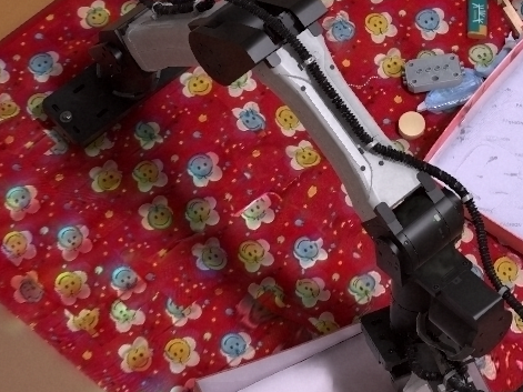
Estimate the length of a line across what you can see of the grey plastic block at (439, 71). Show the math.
Real span ≈ 7.0 cm
Edge pixels: (403, 78), (464, 67)
Span in the image = √((464 − 403)² + (78 − 67)²) = 62 px
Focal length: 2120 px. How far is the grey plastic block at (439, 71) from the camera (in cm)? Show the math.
Distance from the camera = focal length × real span ÷ span in the image = 2120 × 7.0 ÷ 62 = 239.4 cm
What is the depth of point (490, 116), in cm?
238.2
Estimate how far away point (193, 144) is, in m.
2.344
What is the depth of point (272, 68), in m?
1.946
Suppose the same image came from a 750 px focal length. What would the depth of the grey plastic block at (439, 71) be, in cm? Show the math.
Distance from the camera = focal length × real span ÷ span in the image = 750 × 7.0 ÷ 62 = 84.7 cm
